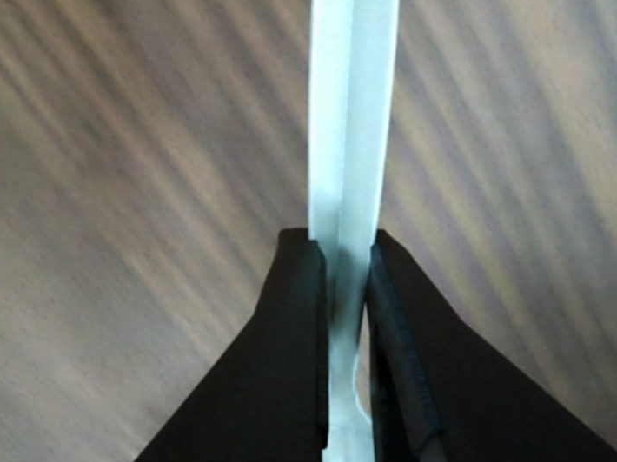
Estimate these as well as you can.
- Check if the spot at [275, 305] is closer to camera than the spot at [480, 300].
- Yes.
- How long would a straight line from the spot at [120, 397] to the spot at [275, 305] be, in centimeters?
- Roughly 12.8 cm.
- How far is the spot at [334, 61] located from the spot at [235, 120], in centimeters?
- Roughly 7.1 cm.
